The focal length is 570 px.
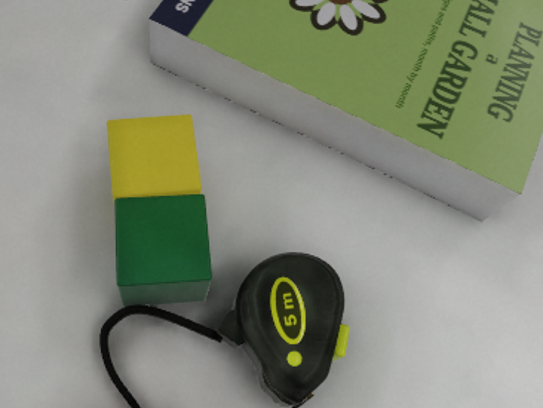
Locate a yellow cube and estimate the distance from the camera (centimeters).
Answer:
(149, 147), 32.3 centimeters

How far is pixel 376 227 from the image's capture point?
384mm

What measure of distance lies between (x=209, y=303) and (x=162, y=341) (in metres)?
0.036

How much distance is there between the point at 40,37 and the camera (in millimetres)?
399

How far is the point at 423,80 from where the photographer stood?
380 mm

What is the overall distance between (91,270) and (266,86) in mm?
160

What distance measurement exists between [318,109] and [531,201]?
16.6 cm

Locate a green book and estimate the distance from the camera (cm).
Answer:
[333, 24], 38.8 cm

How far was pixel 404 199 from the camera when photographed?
396mm

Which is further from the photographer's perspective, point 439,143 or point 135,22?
point 135,22

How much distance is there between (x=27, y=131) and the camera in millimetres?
369

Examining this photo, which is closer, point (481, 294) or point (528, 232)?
point (481, 294)

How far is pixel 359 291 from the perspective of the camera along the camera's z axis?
365 millimetres

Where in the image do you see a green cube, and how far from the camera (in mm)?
[163,224], 307 mm

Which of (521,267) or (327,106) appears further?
(521,267)

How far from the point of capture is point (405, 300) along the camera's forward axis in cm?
36.8

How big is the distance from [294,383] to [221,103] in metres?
0.198

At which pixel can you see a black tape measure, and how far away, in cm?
[278, 303], 31.3 cm

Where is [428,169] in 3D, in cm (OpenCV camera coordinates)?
(10.0, -2.2, 37.6)

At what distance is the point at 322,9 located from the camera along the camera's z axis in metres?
0.391

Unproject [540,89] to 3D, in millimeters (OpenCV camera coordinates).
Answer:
(176, -75, 391)
